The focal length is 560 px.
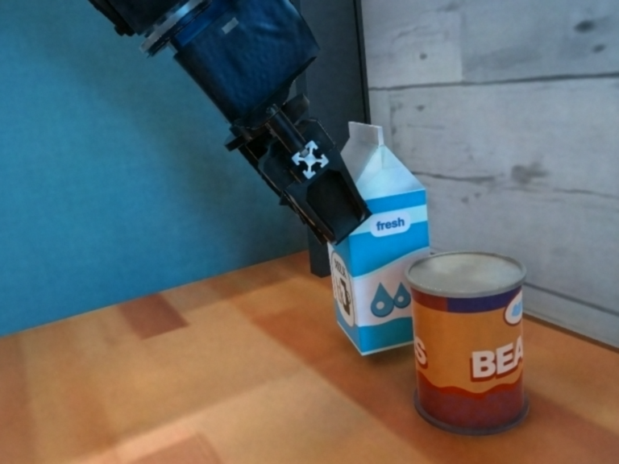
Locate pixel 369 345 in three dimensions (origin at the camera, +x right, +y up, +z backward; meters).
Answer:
(0.028, -0.053, -0.261)

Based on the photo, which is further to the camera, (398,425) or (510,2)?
(510,2)

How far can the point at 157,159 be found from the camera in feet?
1.254

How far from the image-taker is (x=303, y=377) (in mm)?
264

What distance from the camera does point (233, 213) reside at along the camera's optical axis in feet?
1.367

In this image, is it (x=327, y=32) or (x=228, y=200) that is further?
(x=228, y=200)

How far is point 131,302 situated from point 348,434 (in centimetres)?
21.9

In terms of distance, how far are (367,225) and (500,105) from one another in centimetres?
10.2

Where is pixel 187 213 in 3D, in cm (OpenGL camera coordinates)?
(-8.7, 1.3, -39.9)

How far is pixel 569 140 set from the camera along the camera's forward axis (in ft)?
0.834

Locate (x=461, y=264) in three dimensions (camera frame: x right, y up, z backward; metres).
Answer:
(0.060, -0.013, -0.222)

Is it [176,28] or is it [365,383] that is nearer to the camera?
[176,28]

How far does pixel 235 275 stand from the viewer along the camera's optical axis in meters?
0.414

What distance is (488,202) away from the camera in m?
0.306

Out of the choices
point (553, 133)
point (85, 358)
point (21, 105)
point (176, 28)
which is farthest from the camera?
point (21, 105)

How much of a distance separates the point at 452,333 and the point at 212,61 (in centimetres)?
13.8

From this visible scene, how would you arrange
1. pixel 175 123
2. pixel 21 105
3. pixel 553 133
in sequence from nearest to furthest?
1. pixel 553 133
2. pixel 21 105
3. pixel 175 123

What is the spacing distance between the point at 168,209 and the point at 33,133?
0.316 ft

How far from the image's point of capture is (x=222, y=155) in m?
0.404

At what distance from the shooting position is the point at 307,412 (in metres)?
0.236

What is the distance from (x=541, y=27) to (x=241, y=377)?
21.4 cm

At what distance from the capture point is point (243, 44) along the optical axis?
221mm

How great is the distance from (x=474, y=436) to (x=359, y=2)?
274 millimetres
